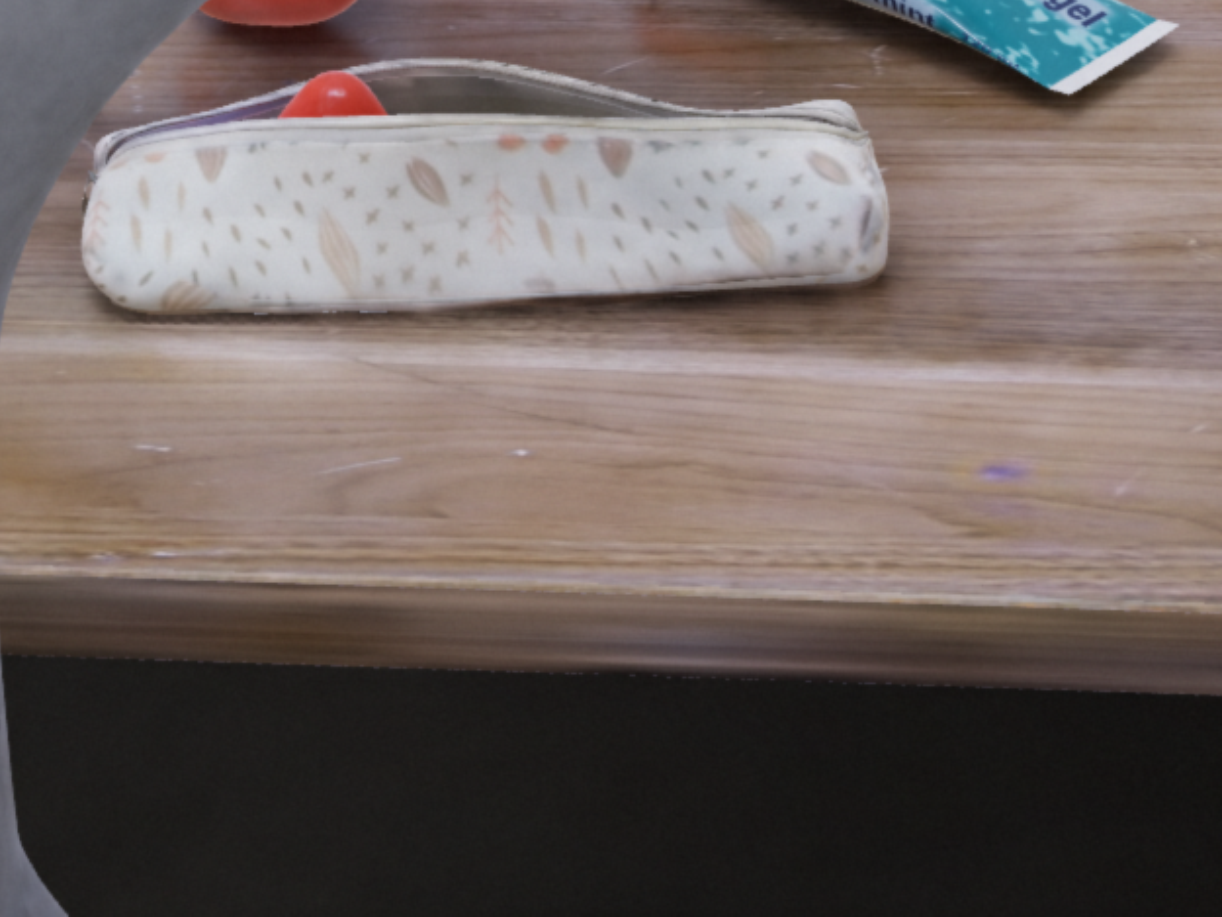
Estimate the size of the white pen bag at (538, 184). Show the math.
Real size ~ 20.8 cm
Edge pixels: (84, 189), (883, 181)
Size in pixels = sqrt((883 - 84)**2 + (189 - 181)**2) = 799 px
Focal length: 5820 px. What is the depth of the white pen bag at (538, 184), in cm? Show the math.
Depth = focal length * real size / size in pixels = 5820 * 20.8 / 799 = 151.5 cm
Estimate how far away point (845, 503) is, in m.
1.424
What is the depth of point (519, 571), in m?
1.396
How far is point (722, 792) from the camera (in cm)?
289.8
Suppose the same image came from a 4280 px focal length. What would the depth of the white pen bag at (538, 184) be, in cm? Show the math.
Depth = focal length * real size / size in pixels = 4280 * 20.8 / 799 = 111.4 cm
